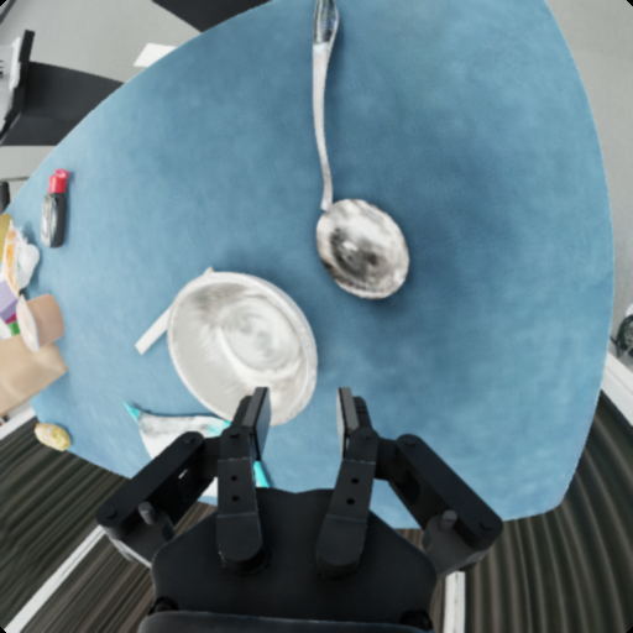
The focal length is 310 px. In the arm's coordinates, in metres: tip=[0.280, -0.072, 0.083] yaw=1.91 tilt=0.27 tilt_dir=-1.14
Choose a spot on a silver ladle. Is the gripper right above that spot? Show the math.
Silver ladle: at (344, 240)
Spot straight below the gripper: (340, 334)
Offset right in the image ~ 0.002 m
Offset up in the image ~ 0.078 m
Image right, in the arm's axes = (cos(yaw), sin(yaw)) = (cos(1.91), sin(1.91)) = (-0.333, 0.943)
Image up, in the arm's axes = (-sin(yaw), cos(yaw)) = (-0.943, -0.333)
Move = offset right * image right + offset up * image up = 0.002 * (-0.333, 0.943) + 0.078 * (-0.943, -0.333) = (-0.074, -0.024) m
Goal = tip + move = (0.280, -0.072) + (-0.074, -0.024) = (0.206, -0.096) m
Distance to move = sqrt((-0.074)**2 + (-0.024)**2) = 0.078 m
Lined up (within 0.02 m)? 0.078 >= 0.02, so no
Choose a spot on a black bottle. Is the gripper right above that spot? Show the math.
Black bottle: at (51, 207)
Spot straight below the gripper: (340, 334)
Offset right in the image ~ -0.370 m
Offset up in the image ~ 0.144 m
Image right, in the arm's axes = (cos(yaw), sin(yaw)) = (cos(1.91), sin(1.91)) = (-0.333, 0.943)
Image up, in the arm's axes = (-sin(yaw), cos(yaw)) = (-0.943, -0.333)
Move = offset right * image right + offset up * image up = -0.370 * (-0.333, 0.943) + 0.144 * (-0.943, -0.333) = (-0.013, -0.397) m
Goal = tip + move = (0.280, -0.072) + (-0.013, -0.397) = (0.267, -0.469) m
Distance to move = sqrt((-0.013)**2 + (-0.397)**2) = 0.397 m
Lined up (within 0.02 m)? 0.397 >= 0.02, so no
